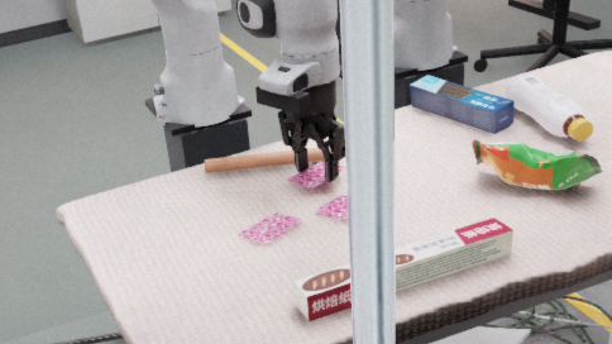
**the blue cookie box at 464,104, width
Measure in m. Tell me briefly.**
Just about 0.07 meters.

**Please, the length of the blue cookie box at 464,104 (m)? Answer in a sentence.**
It's 0.21 meters long.

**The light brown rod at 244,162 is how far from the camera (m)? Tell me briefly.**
Depth: 1.46 meters.

